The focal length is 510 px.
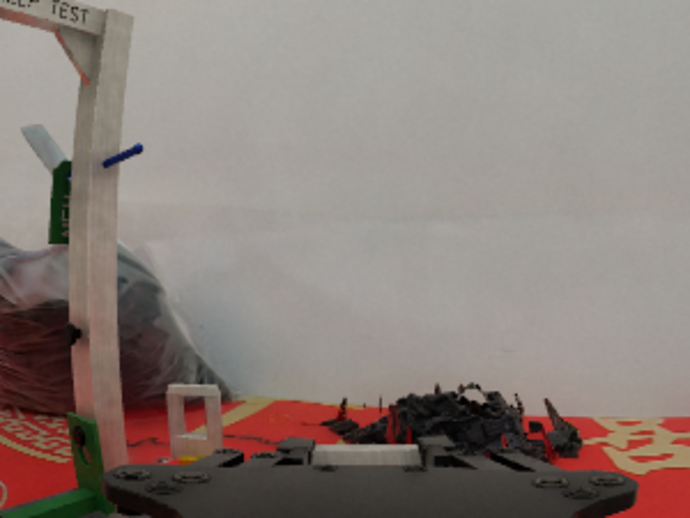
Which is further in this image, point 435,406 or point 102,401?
point 435,406

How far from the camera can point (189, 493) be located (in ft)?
0.22

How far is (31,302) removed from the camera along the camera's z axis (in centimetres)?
46.7

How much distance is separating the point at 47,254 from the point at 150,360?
0.19m

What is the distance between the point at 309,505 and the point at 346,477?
0.056 ft

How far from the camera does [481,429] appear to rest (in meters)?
0.44

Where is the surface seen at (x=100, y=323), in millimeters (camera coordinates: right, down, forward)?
(-155, 39, 296)

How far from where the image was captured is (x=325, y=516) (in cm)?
6.1

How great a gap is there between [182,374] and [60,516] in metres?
0.35

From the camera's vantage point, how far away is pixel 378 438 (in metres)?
0.49

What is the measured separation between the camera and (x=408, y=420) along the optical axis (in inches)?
19.34

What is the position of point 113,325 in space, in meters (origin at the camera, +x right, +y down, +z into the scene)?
(-0.149, 0.041, 0.305)

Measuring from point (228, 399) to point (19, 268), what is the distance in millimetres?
338

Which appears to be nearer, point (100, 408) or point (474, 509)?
point (474, 509)

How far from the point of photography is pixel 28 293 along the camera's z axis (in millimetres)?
460

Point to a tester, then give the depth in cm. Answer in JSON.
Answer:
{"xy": [95, 33], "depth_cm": 29.4}

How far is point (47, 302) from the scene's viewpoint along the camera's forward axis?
0.47 m

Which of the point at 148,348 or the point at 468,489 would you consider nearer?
the point at 468,489
